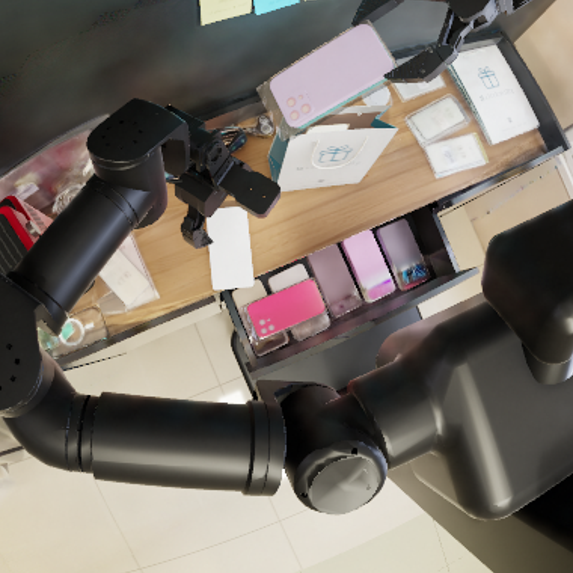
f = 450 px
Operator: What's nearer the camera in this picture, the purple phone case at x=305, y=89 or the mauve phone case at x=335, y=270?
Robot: purple phone case
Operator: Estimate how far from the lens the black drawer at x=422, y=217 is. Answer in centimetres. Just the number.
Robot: 104
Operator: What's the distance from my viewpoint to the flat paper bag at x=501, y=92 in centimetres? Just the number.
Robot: 98
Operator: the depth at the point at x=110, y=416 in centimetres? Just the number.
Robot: 34
